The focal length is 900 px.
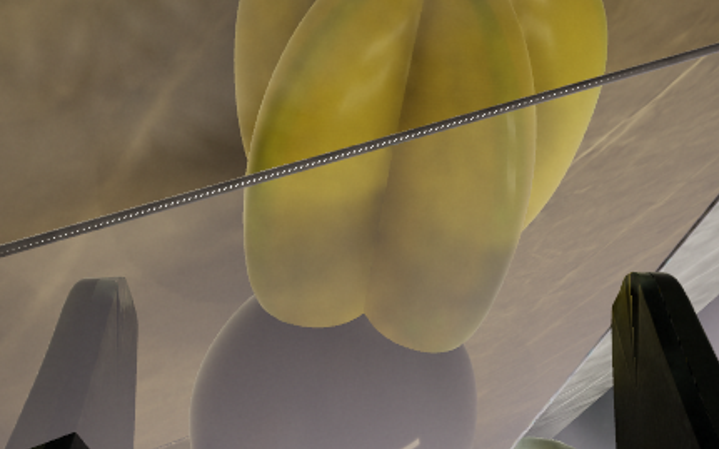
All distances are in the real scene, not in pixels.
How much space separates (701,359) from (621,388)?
19mm

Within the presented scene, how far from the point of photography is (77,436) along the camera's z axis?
0.327 feet

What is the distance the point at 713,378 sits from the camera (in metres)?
0.11

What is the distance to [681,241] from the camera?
0.451ft

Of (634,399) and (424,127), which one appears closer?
(424,127)

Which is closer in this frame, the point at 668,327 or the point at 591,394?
the point at 668,327

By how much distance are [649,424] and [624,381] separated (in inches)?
0.39

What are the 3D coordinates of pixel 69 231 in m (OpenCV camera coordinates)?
(-0.022, 0.001, 0.068)

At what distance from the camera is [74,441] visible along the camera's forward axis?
0.10 m

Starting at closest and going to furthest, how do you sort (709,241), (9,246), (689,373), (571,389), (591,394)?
(9,246) < (689,373) < (709,241) < (571,389) < (591,394)

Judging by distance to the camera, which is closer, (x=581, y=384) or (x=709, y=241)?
(x=709, y=241)

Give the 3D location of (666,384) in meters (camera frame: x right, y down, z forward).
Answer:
(0.037, 0.019, 0.109)

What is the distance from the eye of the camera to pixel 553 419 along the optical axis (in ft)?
1.73

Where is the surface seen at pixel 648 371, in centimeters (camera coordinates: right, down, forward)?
(3.7, 1.9, 11.5)

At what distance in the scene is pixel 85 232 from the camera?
69 mm

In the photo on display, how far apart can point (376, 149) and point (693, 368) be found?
54mm

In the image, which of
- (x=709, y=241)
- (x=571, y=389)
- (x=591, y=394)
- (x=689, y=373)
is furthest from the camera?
(x=591, y=394)

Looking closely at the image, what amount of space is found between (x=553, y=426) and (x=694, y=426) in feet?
1.51

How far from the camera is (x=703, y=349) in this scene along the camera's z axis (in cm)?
11.0

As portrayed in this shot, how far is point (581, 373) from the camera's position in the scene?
1.507 feet

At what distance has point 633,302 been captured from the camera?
121mm

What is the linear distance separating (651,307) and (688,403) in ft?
0.05
